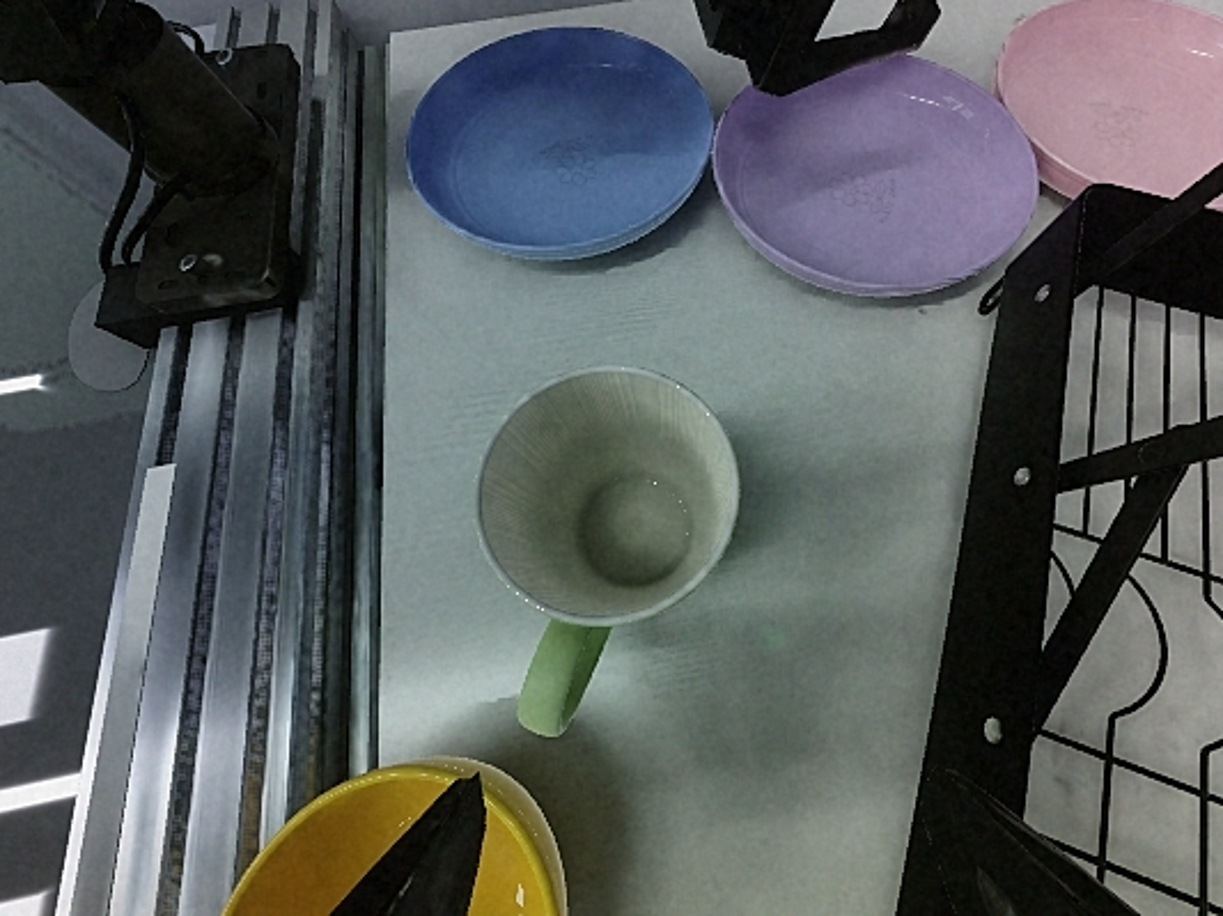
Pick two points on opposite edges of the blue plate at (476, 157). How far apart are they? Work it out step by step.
True span ≈ 20.3 cm
Edge pixels: (406, 142), (713, 142)
Span in pixels = 713 − 406 = 307 px
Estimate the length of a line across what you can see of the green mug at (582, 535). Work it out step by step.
True span ≈ 7.5 cm
Edge pixels: (486, 445), (663, 610)
Span in pixels = √((663 − 486)² + (610 − 445)²) = 242 px
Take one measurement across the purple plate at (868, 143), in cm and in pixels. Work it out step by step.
True span ≈ 19.6 cm
Edge pixels: (725, 208), (1032, 151)
Span in pixels = √((1032 − 725)² + (208 − 151)²) = 312 px
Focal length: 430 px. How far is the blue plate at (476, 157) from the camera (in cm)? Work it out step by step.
Distance from the camera = focal length × true span / span in pixels = 430 × 20.3 / 307 = 28.4 cm
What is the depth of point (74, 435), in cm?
24.8
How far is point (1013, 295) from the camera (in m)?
0.227
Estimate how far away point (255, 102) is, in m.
0.276
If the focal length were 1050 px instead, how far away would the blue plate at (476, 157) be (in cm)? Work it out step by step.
Distance from the camera = focal length × true span / span in pixels = 1050 × 20.3 / 307 = 69.4 cm
